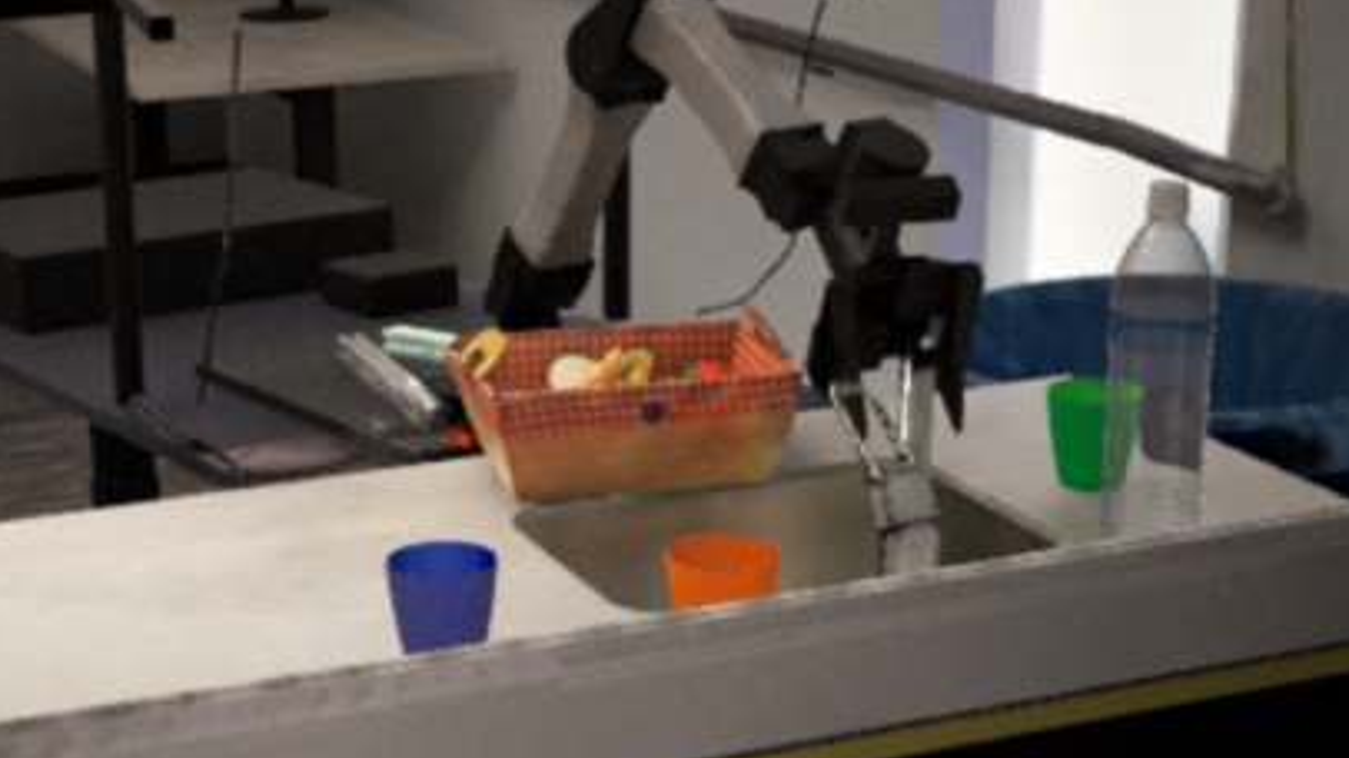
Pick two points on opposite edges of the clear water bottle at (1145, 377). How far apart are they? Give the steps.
Actual span: about 7.2 cm
Edge pixels: (1106, 376), (1209, 381)
Span in the image = sqrt((1209 - 1106)^2 + (381 - 376)^2) = 103 px
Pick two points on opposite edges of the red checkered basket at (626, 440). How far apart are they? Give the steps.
Actual span: about 27.0 cm
Edge pixels: (472, 421), (800, 387)
Span in the image = sqrt((800 - 472)^2 + (421 - 387)^2) = 330 px
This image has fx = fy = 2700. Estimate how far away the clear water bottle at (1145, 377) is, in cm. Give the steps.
Depth = focal length * actual span / span in the image = 2700 * 7.2 / 103 = 188.7 cm
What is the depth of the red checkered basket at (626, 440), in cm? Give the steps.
Depth = focal length * actual span / span in the image = 2700 * 27.0 / 330 = 220.9 cm
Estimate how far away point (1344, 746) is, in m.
2.123
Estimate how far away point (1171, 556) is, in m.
1.791
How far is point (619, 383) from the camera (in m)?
2.157
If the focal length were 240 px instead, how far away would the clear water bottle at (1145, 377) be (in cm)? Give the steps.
Depth = focal length * actual span / span in the image = 240 * 7.2 / 103 = 16.8 cm
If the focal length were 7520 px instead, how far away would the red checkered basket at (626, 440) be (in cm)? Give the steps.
Depth = focal length * actual span / span in the image = 7520 * 27.0 / 330 = 615.3 cm
